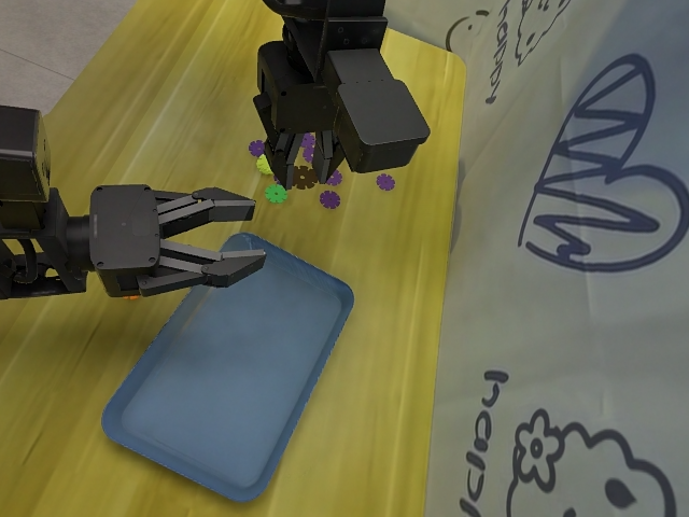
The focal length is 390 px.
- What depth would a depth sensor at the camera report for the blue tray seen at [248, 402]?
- 45.7 centimeters
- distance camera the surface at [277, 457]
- 41.5 centimeters
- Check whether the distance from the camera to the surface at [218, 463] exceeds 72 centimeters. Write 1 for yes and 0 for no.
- 0
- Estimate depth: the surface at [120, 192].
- 32.5 centimeters
